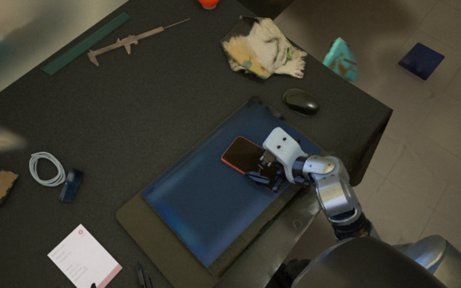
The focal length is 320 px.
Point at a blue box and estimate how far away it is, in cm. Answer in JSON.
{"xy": [425, 58], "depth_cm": 181.8}
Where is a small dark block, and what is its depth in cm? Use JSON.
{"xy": [77, 177], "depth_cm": 75.0}
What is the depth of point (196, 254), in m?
0.632
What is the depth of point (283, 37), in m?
0.937
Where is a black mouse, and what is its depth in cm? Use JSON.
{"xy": [306, 104], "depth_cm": 82.7}
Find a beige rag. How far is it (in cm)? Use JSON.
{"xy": [262, 55], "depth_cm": 88.5}
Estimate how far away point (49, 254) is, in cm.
68.7
